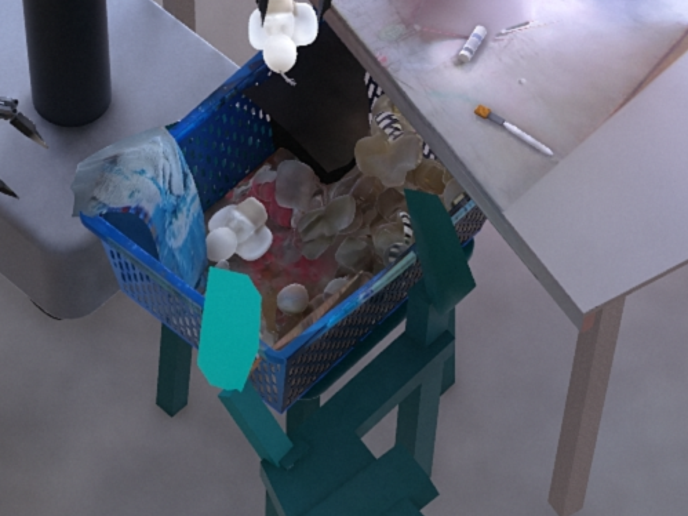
Prompt: What is the depth value of the surface at (317, 370)?
[a] 13.4 ft
[b] 27.6 ft
[c] 3.2 ft
[d] 6.5 ft
Response: [a] 13.4 ft

Prompt: How much distance separates the camera from the surface at (305, 293)?
[a] 2.9 ft
[b] 13.4 ft
[c] 6.2 ft
[d] 1.3 ft
Response: [b] 13.4 ft

Prompt: Give an estimate of the distance between the surface at (305, 293) and the surface at (317, 370).
[a] 0.6 ft
[b] 0.4 ft
Response: [b] 0.4 ft

Prompt: Does the surface at (87, 192) lie beyond 21 ft of the camera?
[a] Yes
[b] No
Response: [b] No

